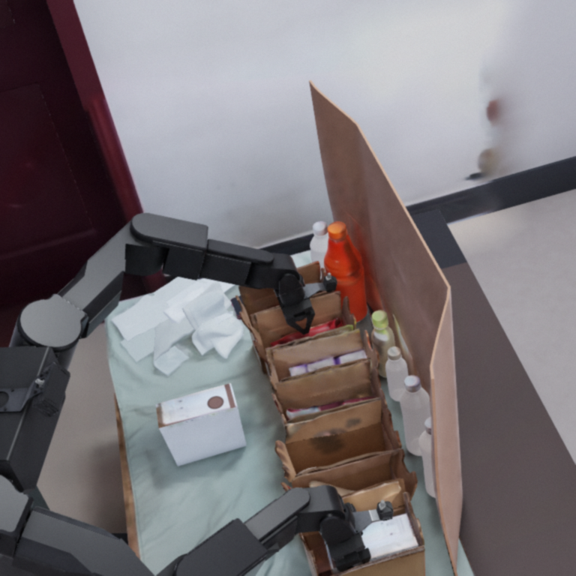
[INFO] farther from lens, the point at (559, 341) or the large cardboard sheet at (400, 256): the point at (559, 341)
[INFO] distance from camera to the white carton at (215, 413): 2.31 m
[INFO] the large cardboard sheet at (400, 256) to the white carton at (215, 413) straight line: 0.55 m
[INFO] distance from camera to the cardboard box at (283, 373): 2.40 m
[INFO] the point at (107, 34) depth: 2.91 m
